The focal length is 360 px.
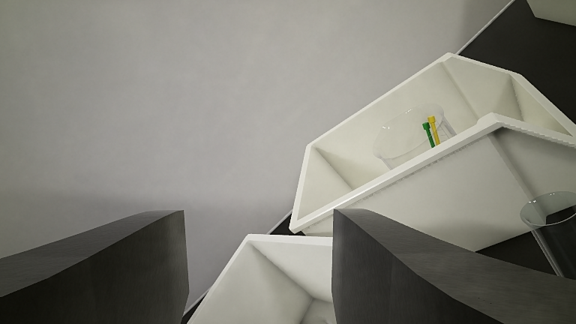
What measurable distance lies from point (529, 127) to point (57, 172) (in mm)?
575

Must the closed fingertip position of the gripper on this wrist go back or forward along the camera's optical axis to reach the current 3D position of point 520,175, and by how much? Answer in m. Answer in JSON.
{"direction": "forward", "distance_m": 0.199}

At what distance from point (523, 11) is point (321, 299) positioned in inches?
21.50

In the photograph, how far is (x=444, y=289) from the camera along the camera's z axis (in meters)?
0.031

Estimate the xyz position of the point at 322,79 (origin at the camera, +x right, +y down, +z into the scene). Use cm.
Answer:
(5.5, -13.4, 57.6)

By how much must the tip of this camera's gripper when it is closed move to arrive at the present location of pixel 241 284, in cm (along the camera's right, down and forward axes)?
(-4.2, 10.9, 29.0)

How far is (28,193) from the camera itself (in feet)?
1.701

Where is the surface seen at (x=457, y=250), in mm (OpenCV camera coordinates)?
(21, 11, 45)

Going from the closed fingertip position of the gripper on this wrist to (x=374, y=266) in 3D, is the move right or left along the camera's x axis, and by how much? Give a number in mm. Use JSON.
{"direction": "right", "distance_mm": 19}

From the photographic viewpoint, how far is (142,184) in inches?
21.74

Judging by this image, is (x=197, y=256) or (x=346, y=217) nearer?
(x=346, y=217)

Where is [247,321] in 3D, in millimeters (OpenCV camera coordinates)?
(-42, 165, 368)

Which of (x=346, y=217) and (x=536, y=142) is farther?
(x=536, y=142)

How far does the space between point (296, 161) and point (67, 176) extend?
348mm

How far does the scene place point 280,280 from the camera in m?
0.398

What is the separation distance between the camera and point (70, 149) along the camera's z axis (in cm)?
51.7

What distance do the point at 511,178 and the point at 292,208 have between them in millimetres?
391

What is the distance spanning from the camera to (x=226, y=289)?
361 mm

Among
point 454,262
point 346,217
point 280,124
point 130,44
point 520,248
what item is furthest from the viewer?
point 280,124

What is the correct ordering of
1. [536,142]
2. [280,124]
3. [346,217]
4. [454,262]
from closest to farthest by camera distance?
[454,262] → [346,217] → [536,142] → [280,124]

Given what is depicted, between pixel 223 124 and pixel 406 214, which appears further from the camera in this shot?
pixel 223 124

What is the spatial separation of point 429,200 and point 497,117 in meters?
0.083

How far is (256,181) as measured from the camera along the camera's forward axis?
0.593m

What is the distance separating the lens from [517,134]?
0.262 m

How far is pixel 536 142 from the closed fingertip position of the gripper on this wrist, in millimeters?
265

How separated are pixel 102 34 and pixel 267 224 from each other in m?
0.381

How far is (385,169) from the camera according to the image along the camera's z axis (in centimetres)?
45.7
